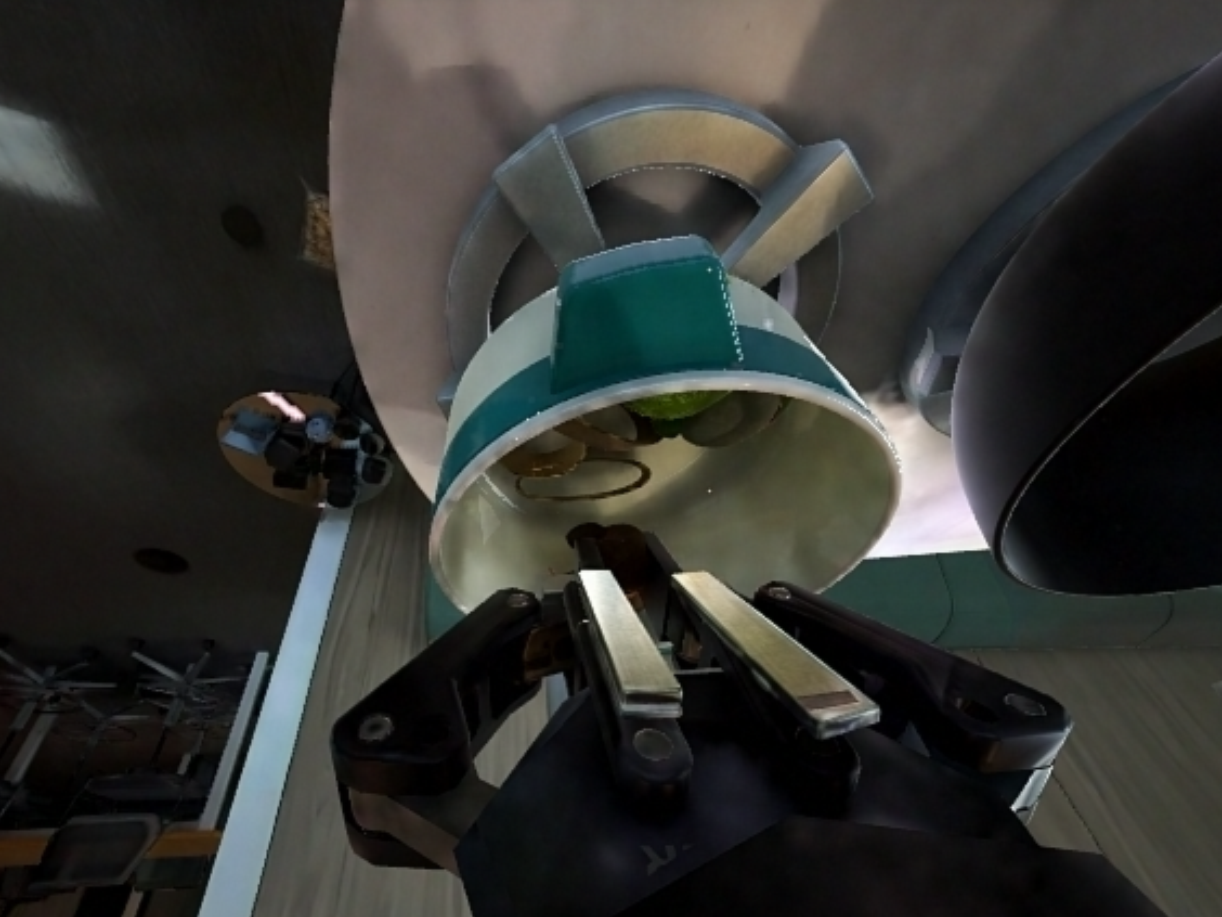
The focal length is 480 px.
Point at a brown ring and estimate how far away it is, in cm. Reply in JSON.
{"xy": [570, 454], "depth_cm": 17.1}
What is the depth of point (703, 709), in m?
0.088
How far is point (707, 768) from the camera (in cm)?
7.6
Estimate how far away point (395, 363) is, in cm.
17.9
